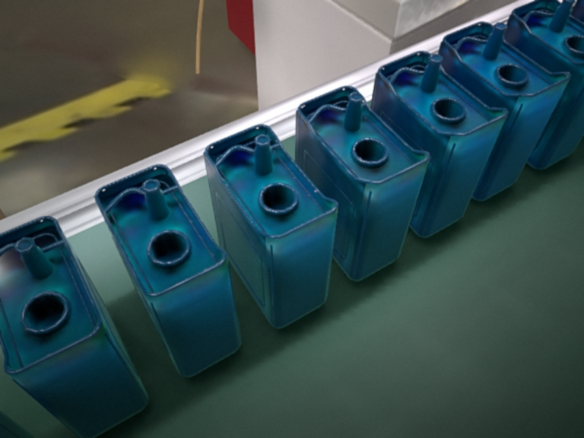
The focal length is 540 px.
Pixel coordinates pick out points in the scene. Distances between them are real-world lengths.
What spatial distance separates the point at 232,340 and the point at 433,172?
184 millimetres

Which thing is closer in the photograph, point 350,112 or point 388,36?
point 350,112

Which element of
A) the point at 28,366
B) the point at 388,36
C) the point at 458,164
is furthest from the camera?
the point at 388,36

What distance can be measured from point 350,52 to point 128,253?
48.2 cm

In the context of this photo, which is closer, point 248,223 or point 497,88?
point 248,223

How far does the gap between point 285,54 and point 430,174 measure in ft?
1.63

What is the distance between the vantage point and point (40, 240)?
0.31 meters

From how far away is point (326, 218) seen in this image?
0.31m

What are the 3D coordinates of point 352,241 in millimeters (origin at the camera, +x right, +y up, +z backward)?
(43, -16, -380)

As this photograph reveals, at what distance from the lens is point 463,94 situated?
392mm

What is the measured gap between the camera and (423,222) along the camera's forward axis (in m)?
0.42

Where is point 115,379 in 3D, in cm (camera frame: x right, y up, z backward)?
(-10.0, -9.1, -30.5)

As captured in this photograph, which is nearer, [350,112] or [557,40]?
[350,112]

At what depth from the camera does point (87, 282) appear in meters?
0.31

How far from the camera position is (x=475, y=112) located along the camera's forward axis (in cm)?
38.1

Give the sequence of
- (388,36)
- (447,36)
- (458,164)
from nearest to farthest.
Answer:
(458,164) < (447,36) < (388,36)

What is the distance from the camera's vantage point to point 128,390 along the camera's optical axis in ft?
1.06

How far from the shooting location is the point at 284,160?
351mm

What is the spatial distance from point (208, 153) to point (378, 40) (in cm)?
36.9

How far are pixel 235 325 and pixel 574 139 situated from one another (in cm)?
34.2

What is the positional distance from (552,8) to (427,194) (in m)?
0.21

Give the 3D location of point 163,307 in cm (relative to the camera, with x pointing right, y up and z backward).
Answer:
(-6.9, -4.7, -28.5)

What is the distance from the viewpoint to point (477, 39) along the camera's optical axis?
420 mm
